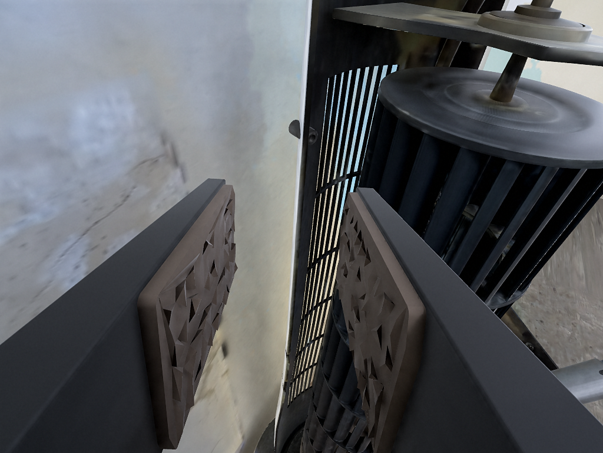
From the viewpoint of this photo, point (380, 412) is 43 mm away.
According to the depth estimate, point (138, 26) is 164 mm from the camera.
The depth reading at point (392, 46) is 176 mm.
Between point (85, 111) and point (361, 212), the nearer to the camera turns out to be point (361, 212).
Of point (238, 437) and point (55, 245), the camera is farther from point (238, 437).
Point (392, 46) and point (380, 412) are 185 mm apart.
